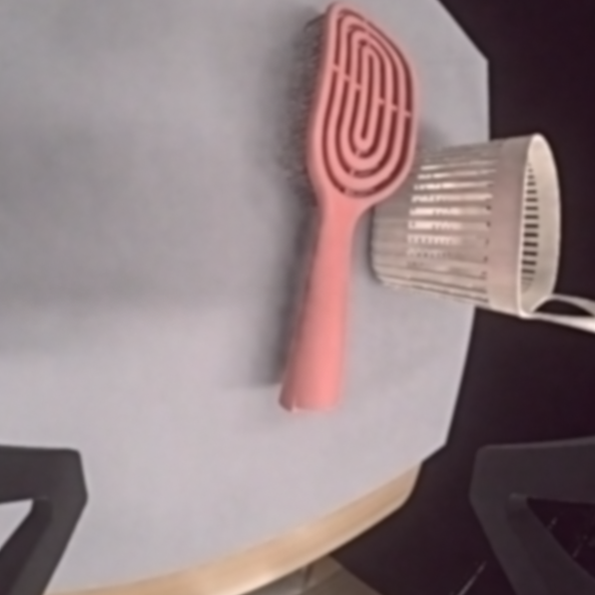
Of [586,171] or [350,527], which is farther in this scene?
[586,171]

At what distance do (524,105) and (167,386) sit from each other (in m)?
1.509

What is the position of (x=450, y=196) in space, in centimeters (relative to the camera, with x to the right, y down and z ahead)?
(14.2, -8.8, 30.1)

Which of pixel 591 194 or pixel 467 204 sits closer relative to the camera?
pixel 467 204

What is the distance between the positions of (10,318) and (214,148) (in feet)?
0.371

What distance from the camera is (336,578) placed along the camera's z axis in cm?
120.2

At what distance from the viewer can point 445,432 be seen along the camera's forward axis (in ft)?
1.335

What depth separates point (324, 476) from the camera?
0.251 metres

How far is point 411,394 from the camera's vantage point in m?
0.316

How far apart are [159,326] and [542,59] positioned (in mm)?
1603

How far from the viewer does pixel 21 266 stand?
10.5cm

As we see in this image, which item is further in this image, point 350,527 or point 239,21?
point 350,527

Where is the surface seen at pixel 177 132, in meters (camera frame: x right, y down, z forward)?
(-0.051, -0.069, 0.135)

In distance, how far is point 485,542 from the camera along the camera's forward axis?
2.982 feet

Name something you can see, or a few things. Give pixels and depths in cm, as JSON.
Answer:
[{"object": "pink hairbrush", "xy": [366, 115], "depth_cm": 16.4}, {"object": "white slotted basket", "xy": [471, 211], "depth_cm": 30.5}]

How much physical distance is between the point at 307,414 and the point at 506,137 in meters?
1.380

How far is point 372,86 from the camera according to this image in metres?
0.161

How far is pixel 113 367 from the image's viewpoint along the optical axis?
13.7 cm
